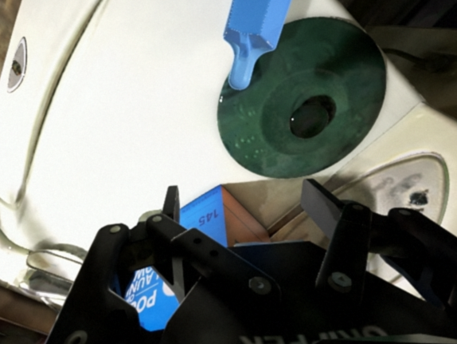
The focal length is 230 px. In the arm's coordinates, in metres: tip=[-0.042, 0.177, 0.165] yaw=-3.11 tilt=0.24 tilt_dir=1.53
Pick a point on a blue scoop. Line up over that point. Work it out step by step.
Blue scoop: at (253, 4)
Where the gripper would land: (216, 103)
Error right in the image ≈ 0.042 m
Error up in the image ≈ 0.121 m
Image right, in the arm's axes = (cos(yaw), sin(yaw)) = (cos(-3.11), sin(-3.11)) = (-1.000, -0.032)
Image up, in the arm's axes = (-sin(yaw), cos(yaw)) = (0.032, -1.000)
Move = error right * image right + error up * image up = 0.042 * (-1.000, -0.032) + 0.121 * (0.032, -1.000) = (-0.038, -0.122) m
New position = tip + move = (-0.042, 0.177) + (-0.038, -0.122) = (-0.080, 0.055) m
Length of the move = sqrt((-0.038)^2 + (-0.122)^2) = 0.128 m
Lined up to begin with (within 0.02 m)? 0.128 >= 0.02, so no
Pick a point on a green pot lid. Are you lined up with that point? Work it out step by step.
Green pot lid: at (322, 120)
Where the gripper would land: (216, 103)
Error right in the image ≈ 0.140 m
Error up in the image ≈ -0.013 m
Image right, in the arm's axes = (cos(yaw), sin(yaw)) = (cos(-3.11), sin(-3.11)) = (-1.000, -0.032)
Image up, in the arm's axes = (-sin(yaw), cos(yaw)) = (0.032, -1.000)
Move = error right * image right + error up * image up = 0.140 * (-1.000, -0.032) + (-0.013) * (0.032, -1.000) = (-0.140, 0.009) m
New position = tip + move = (-0.042, 0.177) + (-0.140, 0.009) = (-0.182, 0.186) m
Length of the move = sqrt((-0.140)^2 + 0.009^2) = 0.140 m
Lined up (within 0.02 m)? 0.140 >= 0.02, so no
